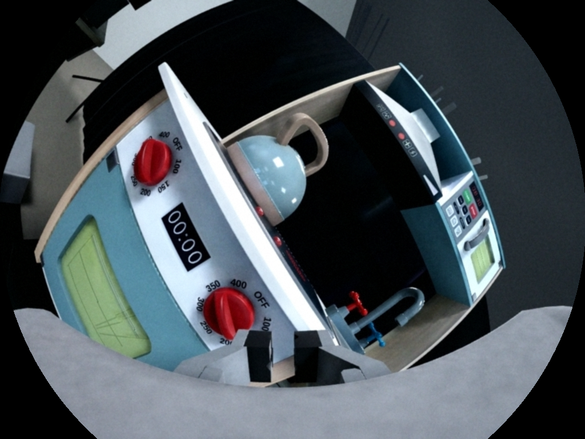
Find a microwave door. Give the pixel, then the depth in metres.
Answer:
(473, 253), 0.280 metres

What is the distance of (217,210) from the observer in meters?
0.139

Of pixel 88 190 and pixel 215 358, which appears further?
pixel 88 190

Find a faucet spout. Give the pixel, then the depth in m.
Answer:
(404,292), 0.325 m

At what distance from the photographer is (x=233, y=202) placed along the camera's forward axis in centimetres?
12.7

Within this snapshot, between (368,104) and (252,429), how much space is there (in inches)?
14.77

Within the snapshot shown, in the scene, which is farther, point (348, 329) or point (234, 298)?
point (348, 329)

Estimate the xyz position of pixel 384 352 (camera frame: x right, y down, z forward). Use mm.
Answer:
(191, 277, 326)

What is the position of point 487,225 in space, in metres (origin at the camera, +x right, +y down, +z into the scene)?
(0.368, 0.011, 0.255)

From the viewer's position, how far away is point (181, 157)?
0.140 metres

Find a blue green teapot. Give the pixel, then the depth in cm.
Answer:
(284, 191), 23.4 cm

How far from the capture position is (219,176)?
12.5 cm

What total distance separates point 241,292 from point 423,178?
12.18 inches

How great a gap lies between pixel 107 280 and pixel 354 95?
44.7 cm

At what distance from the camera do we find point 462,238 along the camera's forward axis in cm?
27.2

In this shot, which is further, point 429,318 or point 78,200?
point 429,318

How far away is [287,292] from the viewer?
11.9cm

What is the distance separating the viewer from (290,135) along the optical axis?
23.5 cm

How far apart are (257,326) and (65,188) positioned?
113.8cm

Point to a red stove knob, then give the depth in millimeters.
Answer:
(230,306), 126 millimeters

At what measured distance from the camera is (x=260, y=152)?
0.223 m
